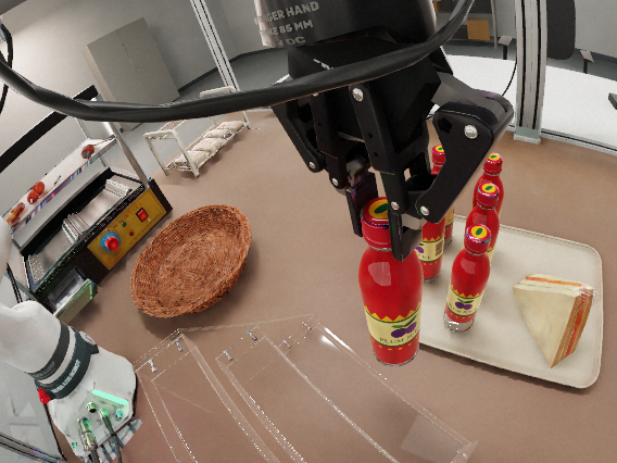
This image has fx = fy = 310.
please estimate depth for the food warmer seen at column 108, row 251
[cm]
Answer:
68.4 centimeters
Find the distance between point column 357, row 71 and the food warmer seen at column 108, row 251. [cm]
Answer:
81.5 centimeters
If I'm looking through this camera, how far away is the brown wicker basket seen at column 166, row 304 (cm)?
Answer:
57.0 centimeters
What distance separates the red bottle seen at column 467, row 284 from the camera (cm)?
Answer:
31.8 centimeters
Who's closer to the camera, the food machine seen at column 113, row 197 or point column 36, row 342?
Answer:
point column 36, row 342
